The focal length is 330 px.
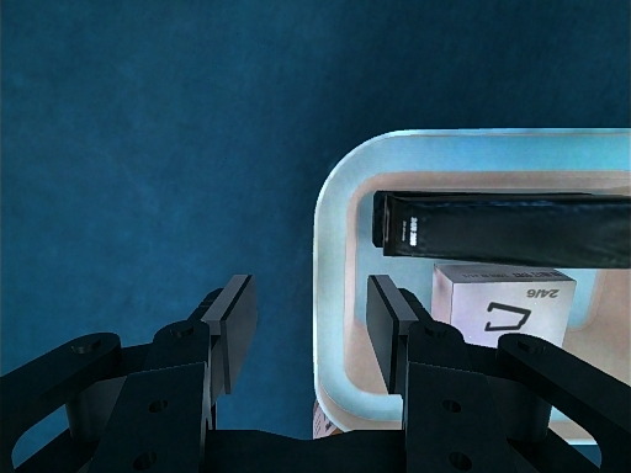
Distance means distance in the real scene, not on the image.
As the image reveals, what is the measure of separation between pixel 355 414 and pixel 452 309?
6.8 cm

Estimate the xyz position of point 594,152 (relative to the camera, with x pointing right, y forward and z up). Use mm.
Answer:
(107, 124, 32)

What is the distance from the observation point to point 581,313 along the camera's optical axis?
19.4cm

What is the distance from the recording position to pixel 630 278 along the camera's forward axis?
17.2 cm

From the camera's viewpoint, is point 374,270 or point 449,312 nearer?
point 449,312

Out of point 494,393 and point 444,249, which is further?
point 444,249

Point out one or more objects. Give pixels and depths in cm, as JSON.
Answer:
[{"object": "black stapler", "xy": [530, 230], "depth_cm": 13.0}]

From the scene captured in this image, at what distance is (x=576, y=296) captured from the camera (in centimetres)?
19.2

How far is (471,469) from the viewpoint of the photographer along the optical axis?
3.7cm

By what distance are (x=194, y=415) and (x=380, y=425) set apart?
12.9 centimetres

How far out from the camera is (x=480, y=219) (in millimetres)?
133

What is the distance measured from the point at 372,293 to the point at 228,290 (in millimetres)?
47

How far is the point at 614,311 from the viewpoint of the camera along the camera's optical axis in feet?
0.589

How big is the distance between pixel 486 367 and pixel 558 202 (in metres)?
0.093

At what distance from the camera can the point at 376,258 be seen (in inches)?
7.33

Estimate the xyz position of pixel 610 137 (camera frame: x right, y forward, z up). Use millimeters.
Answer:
(112, 123, 38)

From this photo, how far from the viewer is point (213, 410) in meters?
0.078

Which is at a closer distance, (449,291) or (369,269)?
(449,291)
